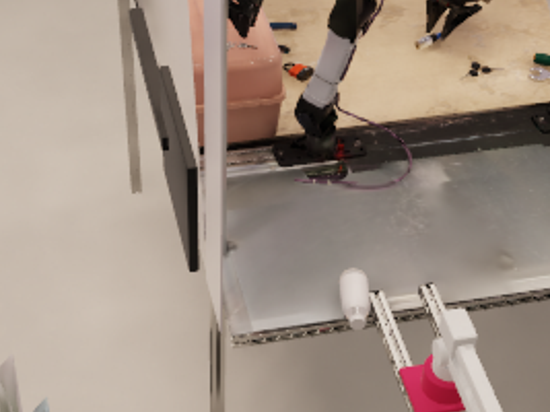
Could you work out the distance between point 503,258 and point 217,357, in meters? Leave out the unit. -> 0.66
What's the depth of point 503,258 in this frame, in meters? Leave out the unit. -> 2.37
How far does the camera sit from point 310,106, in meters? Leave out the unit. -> 2.50
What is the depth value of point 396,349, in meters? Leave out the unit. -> 2.16
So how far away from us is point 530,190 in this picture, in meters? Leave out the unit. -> 2.53
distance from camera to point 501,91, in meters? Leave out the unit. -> 2.80
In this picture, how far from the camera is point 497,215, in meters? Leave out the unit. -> 2.47
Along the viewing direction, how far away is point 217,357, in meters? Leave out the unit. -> 2.58
